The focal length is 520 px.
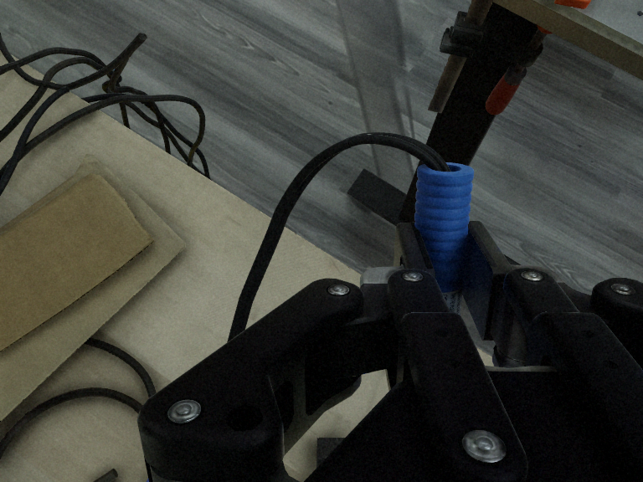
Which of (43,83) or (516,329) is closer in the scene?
(516,329)

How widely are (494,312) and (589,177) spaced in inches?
57.39

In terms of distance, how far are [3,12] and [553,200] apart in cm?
171.4

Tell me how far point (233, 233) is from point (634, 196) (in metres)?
1.358

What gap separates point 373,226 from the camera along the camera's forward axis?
137.2 centimetres

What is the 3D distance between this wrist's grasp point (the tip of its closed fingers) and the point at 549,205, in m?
1.347

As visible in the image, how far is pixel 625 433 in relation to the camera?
73 mm

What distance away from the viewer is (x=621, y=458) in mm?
72

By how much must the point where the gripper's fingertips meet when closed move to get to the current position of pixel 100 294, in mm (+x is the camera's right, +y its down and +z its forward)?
(-192, 34, 189)

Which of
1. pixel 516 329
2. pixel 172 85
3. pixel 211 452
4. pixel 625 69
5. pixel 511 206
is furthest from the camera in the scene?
pixel 172 85

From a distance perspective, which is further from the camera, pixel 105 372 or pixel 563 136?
pixel 563 136

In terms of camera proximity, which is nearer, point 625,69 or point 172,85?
point 625,69

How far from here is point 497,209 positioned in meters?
1.383

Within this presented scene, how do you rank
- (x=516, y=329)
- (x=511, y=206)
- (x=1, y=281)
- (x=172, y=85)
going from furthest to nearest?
(x=172, y=85), (x=511, y=206), (x=1, y=281), (x=516, y=329)

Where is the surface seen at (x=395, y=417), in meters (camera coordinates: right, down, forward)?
(0.012, 0.029, 0.085)

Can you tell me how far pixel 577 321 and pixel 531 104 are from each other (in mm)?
1538

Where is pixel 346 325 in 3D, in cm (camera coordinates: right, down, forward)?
(0.6, 1.9, 11.7)

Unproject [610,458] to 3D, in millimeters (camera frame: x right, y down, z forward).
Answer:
(42, 31, 74)

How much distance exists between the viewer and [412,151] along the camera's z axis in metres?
0.154

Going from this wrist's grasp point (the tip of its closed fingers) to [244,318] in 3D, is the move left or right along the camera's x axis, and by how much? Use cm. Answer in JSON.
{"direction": "left", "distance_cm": 6.6}

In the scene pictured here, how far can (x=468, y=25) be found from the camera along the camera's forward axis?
52.4 centimetres

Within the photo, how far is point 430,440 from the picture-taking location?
0.253ft

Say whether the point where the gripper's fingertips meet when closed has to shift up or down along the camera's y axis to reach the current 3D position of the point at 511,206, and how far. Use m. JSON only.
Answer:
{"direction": "up", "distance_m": 0.096}

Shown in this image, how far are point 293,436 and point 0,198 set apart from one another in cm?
38.4

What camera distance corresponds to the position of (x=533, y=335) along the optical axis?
106 mm

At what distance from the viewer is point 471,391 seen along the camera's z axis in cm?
8.1
